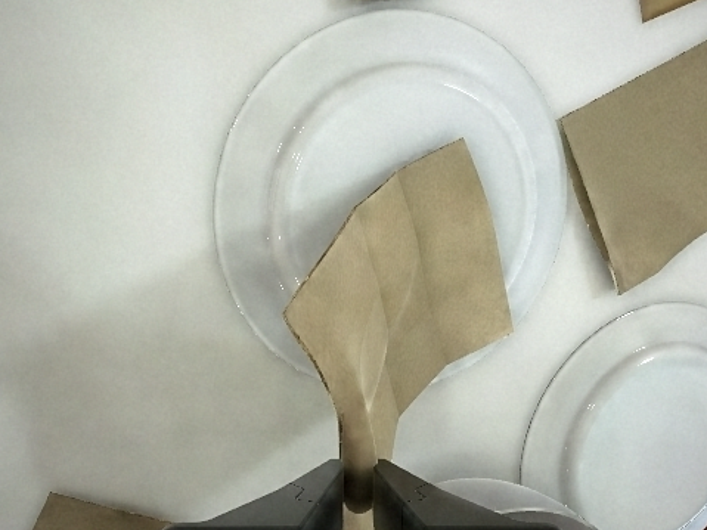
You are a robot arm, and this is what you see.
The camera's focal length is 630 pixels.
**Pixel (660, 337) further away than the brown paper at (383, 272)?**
yes

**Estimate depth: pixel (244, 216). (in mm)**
roughly 282 millimetres

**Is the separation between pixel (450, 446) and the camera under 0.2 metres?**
no

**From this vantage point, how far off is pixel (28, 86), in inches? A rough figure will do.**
roughly 10 inches

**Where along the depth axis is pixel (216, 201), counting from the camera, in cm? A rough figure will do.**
roughly 28 centimetres

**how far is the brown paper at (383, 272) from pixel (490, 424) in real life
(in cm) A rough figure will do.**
roughly 15 centimetres

